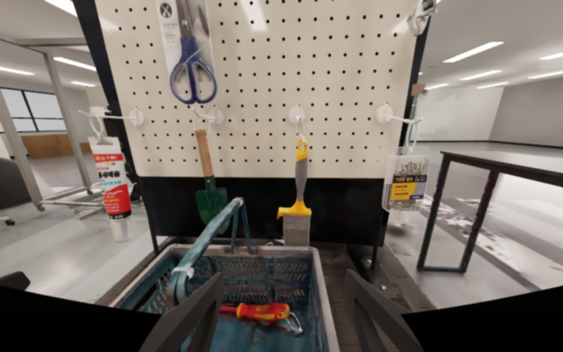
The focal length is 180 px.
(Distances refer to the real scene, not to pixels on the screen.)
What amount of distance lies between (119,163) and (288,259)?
365mm

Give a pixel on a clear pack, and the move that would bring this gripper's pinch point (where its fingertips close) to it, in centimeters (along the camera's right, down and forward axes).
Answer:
(398, 182), offset (19.7, -5.6, 19.0)

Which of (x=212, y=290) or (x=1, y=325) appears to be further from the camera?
(x=212, y=290)

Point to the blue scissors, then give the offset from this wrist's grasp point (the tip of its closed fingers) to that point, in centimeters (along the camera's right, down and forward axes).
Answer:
(191, 56), offset (-13.8, -24.9, 15.8)

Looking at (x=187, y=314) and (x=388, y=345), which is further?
(x=388, y=345)

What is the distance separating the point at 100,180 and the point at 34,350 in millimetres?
455

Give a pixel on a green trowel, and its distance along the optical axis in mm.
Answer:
(217, 202), 362 mm

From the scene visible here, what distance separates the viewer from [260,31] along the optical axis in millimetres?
337

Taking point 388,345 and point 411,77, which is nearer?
point 388,345

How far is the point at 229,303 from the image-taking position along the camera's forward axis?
38.6 centimetres

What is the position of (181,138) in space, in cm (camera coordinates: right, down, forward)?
(-22.4, -8.3, 40.4)

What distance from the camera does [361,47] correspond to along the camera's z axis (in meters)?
0.335

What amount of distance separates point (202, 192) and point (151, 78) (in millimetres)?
261

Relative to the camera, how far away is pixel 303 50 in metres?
0.342

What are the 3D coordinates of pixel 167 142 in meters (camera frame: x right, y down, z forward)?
(-0.259, -0.076, 0.409)

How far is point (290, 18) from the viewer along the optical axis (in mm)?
329

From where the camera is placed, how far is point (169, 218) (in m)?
0.607

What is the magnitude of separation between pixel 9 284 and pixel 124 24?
1.452 feet

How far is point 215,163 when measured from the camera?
415 mm

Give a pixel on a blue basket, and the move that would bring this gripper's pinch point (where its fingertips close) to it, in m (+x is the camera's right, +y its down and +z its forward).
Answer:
(270,335), offset (-0.023, 0.232, 0.221)

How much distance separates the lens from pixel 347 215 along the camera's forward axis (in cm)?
54.8
